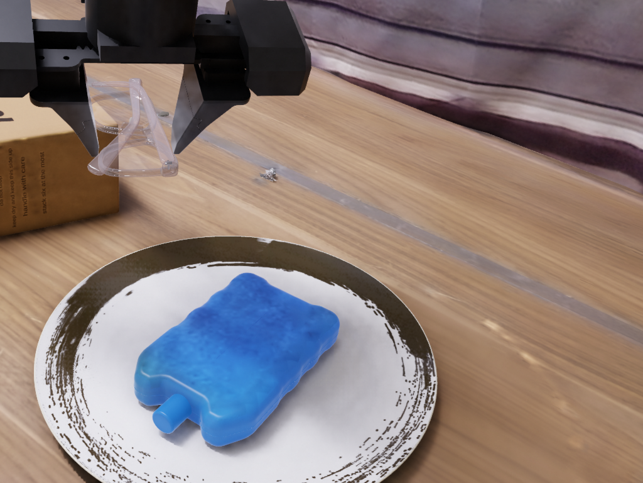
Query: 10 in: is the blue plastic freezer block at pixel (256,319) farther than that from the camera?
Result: Yep.
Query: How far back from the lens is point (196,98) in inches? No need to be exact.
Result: 16 in.
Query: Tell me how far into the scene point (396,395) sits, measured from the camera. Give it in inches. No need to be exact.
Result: 18 in.
